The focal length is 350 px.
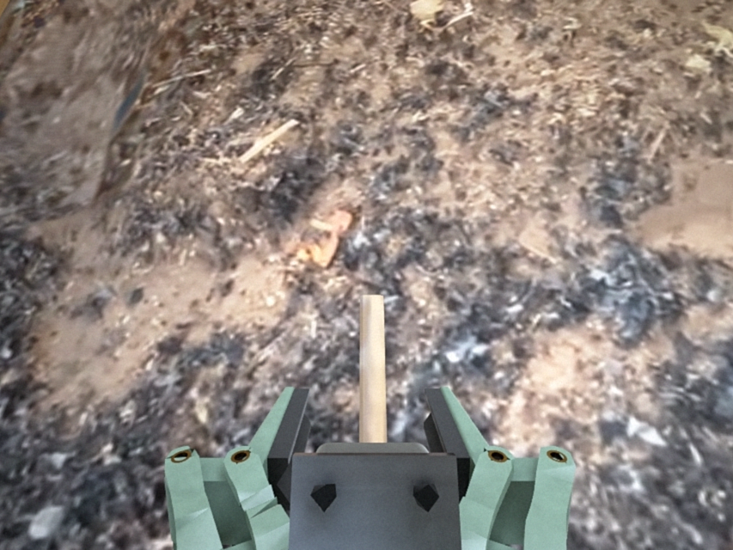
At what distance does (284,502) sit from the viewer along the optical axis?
126 mm

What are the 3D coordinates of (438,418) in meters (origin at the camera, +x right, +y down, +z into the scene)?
(0.030, 0.058, 0.146)

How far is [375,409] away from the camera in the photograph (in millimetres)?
195

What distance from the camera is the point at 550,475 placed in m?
0.11

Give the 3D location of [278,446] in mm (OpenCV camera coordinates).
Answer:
(-32, 61, 129)

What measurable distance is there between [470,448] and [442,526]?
0.08 meters

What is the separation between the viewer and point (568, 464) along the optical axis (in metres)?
0.11

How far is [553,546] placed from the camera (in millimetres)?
85

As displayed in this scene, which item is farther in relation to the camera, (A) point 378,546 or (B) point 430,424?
(B) point 430,424

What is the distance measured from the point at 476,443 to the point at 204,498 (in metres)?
0.09

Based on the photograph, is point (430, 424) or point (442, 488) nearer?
point (442, 488)

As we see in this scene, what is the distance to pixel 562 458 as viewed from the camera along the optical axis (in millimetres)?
116

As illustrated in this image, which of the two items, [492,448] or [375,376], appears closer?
[492,448]

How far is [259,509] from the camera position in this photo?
0.310ft

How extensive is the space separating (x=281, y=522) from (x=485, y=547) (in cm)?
5.1

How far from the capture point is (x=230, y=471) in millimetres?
108

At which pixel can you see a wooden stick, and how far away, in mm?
[369, 353], 207 mm

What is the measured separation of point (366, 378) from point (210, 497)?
10.4cm
